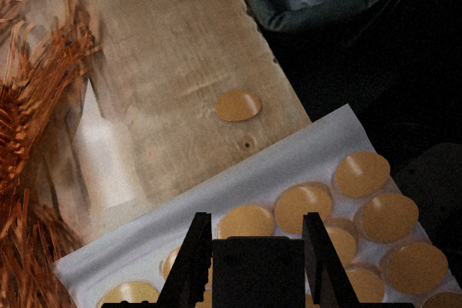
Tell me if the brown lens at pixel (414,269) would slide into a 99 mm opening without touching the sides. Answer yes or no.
Yes.

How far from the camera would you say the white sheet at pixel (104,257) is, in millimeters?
249 mm.

